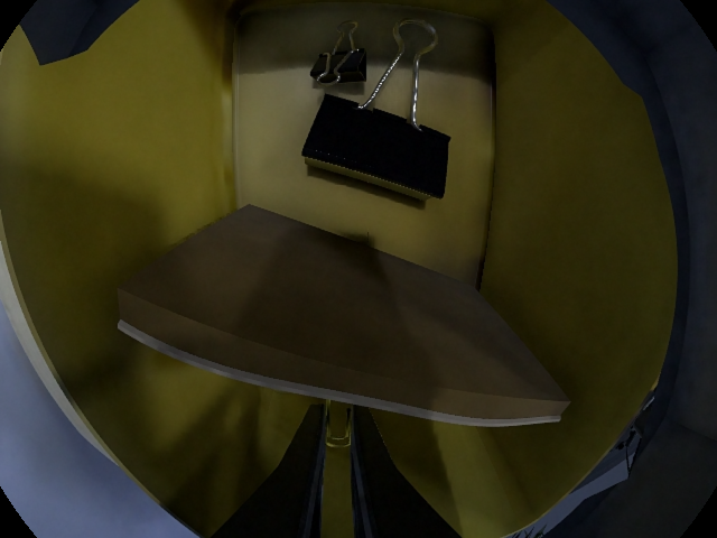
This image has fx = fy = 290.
The large black binder clip @ (404, 166) and the brown divider @ (345, 304) differ in depth, and the closer of them is the brown divider.
Looking through the camera, the small black binder clip @ (350, 68) is about 0.08m away.
In this image, the depth of the surface at (180, 376) is roughly 0.07m.
The surface at (551, 410) is at a depth of 0.06m.
The estimated distance from the surface at (565, 371) to the large black binder clip @ (404, 166) is 0.09m.
The surface at (345, 17) lies at roughly 0.09m from the camera.
Seen from the camera, the surface at (267, 40) lies at a depth of 0.09m.
